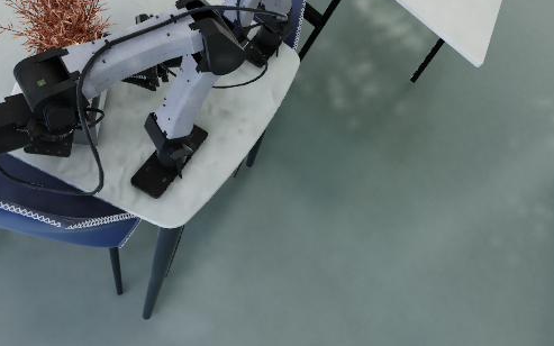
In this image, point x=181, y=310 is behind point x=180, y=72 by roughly 0.81 meters.
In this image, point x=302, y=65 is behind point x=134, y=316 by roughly 0.70 meters.
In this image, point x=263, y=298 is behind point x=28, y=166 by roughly 0.43 meters.
